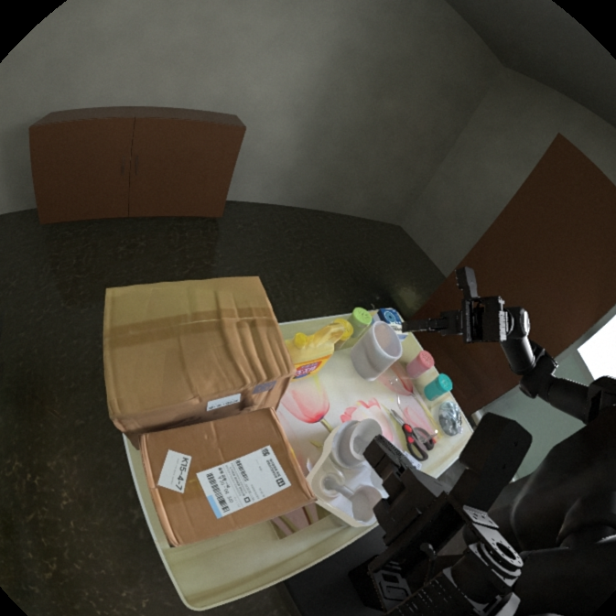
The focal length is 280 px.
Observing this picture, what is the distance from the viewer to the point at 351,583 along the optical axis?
620 millimetres

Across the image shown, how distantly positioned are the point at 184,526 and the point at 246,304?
384 millimetres

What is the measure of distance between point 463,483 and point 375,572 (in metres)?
0.106

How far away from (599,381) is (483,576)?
1.945 ft

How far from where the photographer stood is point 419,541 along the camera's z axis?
0.161 meters

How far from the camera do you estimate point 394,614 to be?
97mm

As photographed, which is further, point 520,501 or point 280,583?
point 280,583

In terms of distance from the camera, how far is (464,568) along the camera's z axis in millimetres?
96

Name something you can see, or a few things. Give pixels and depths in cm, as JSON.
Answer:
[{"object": "white container", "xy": [385, 343], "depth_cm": 79.6}, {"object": "clear bottle", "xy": [422, 420], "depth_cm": 66.8}, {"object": "brown cardboard box", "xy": [197, 464], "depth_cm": 34.3}]

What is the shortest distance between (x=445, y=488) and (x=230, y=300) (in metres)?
0.436

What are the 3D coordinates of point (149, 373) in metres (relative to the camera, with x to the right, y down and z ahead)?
(-0.226, 0.091, 0.345)

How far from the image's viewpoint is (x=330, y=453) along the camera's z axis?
1.780 ft

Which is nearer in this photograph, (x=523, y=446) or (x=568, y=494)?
(x=523, y=446)

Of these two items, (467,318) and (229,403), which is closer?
(229,403)

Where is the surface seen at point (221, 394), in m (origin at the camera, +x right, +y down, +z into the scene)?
(-0.130, 0.127, 0.389)

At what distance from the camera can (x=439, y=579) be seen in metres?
0.099

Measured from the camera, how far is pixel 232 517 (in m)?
0.307

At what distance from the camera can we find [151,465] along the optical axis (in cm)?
31.2
